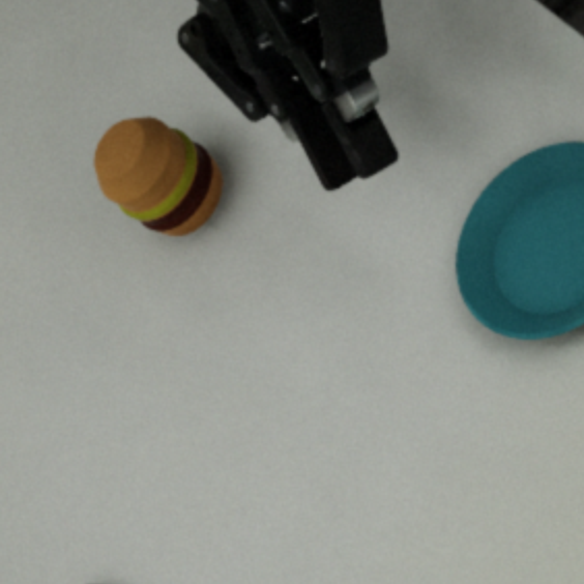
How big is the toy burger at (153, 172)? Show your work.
Physical span ≈ 7.0 cm
Endpoints: (101, 137), (212, 212)
Apparent span = √((212 - 101)² + (212 - 137)²) = 134 px
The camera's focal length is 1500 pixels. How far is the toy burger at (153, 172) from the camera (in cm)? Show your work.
Depth = focal length · physical span / apparent span = 1500 · 7.0 / 134 = 78.4 cm
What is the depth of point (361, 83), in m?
0.65
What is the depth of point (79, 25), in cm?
93.1
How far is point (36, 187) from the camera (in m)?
0.90
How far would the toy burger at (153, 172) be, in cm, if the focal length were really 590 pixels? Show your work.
Depth = focal length · physical span / apparent span = 590 · 7.0 / 134 = 30.8 cm
